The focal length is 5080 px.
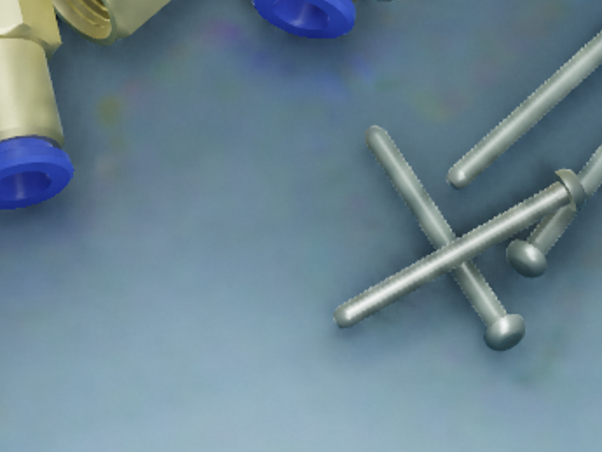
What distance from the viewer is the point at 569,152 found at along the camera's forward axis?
60.1 centimetres

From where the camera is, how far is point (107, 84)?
23.85 inches

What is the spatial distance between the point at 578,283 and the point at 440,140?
25mm

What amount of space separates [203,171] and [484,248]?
36mm

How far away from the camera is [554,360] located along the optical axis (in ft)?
1.93

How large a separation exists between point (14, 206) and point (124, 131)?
0.02m

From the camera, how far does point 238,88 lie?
606 mm

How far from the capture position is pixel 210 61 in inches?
23.91

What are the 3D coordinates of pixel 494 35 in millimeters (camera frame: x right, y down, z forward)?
(23, -23, 609)

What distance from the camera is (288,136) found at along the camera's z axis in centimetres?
60.2

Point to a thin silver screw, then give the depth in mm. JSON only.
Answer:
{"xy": [574, 199], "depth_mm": 589}

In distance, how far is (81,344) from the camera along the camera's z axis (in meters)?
0.59

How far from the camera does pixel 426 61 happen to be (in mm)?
607

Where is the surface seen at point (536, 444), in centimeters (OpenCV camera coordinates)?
(2.7, 2.5, 58.2)
